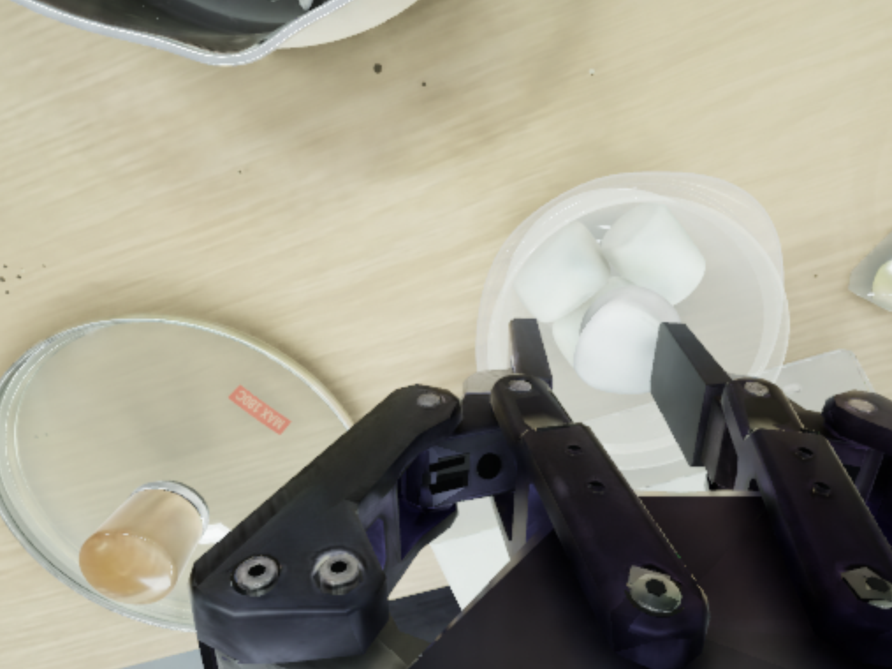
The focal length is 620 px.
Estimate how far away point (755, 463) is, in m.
0.10
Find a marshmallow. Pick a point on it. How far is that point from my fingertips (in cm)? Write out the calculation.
Where the fingertips would meet: pixel (594, 352), depth: about 17.1 cm
Marshmallow: pixel (674, 263), depth: about 21.0 cm
Forward = object depth - fingertip depth = 21.0 - 17.1 = 3.9 cm
Right of the fingertips: about 3.4 cm
Down from the fingertips: about -2.9 cm
Distance = sqrt(forward^2 + right^2 + down^2) = sqrt(3.9^2 + 3.4^2 + (-2.9)^2) = 5.9 cm
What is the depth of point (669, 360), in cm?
15.8
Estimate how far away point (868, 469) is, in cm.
11.9
